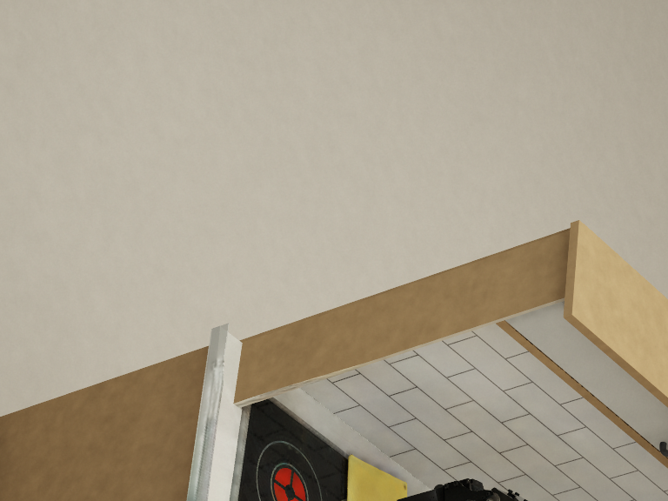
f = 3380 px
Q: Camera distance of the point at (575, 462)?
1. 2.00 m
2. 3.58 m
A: 2
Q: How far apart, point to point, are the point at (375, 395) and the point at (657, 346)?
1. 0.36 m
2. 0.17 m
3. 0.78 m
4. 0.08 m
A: 1
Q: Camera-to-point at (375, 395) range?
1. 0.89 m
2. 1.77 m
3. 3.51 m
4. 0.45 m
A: 3
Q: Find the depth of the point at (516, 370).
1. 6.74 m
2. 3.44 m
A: 2
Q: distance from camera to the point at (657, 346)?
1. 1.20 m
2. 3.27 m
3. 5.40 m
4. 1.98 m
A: 2
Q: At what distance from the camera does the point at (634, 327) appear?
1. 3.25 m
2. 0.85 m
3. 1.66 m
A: 1
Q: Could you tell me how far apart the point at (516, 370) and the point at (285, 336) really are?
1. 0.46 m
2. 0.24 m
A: 2
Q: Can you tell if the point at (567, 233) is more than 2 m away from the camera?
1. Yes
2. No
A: 1
